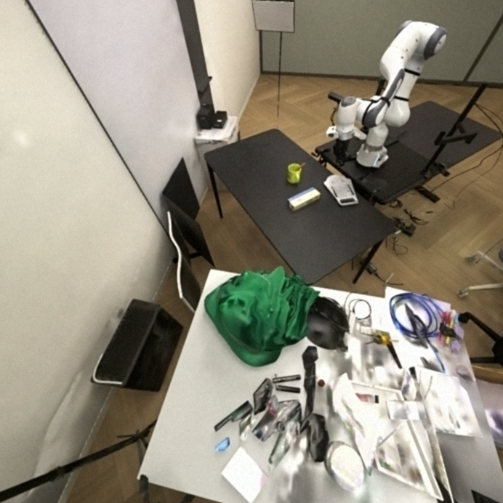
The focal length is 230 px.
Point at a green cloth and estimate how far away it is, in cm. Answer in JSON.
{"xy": [247, 315], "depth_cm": 86.3}
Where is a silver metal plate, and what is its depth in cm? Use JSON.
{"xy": [337, 187], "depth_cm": 153.8}
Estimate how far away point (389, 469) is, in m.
0.780
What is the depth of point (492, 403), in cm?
118.5
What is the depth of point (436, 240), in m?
2.229
